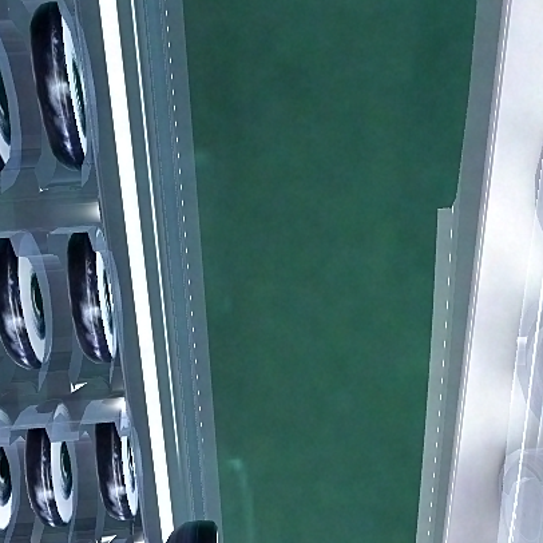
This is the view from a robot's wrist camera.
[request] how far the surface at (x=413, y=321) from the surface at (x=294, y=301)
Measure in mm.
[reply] Best guess: 41 mm.
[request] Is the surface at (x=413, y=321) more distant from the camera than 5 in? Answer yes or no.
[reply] Yes.
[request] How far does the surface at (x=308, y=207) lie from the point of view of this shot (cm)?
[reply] Roughly 20.8 cm from the viewpoint.
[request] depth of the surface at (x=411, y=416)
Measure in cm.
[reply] It's roughly 23.1 cm from the lens.
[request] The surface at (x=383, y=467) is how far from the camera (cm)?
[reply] Estimated at 23.5 cm.
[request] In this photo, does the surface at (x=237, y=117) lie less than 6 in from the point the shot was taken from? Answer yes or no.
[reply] No.
